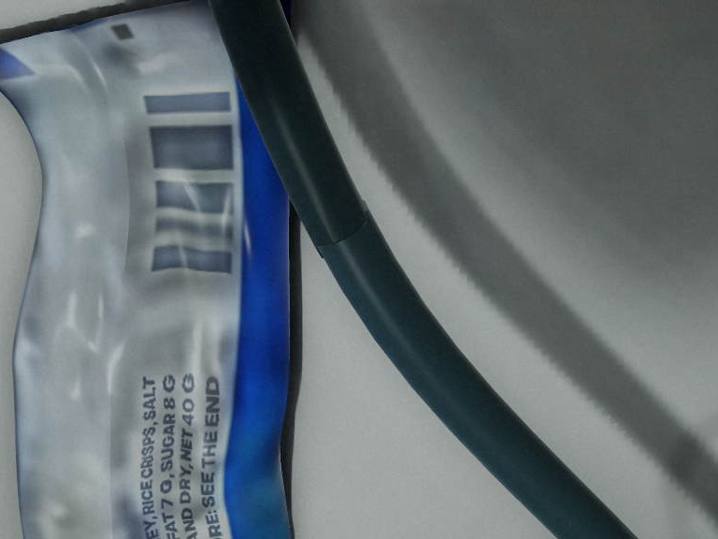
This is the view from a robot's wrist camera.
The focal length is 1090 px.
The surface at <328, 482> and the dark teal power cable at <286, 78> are 8.9 cm apart.
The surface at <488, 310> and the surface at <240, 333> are 4.1 cm apart.
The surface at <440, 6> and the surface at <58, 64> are 5.5 cm apart.
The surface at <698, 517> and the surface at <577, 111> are 8.4 cm apart.
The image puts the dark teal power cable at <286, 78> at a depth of 13.5 cm.
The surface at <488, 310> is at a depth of 18.0 cm.
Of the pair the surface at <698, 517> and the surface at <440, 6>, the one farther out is the surface at <698, 517>.
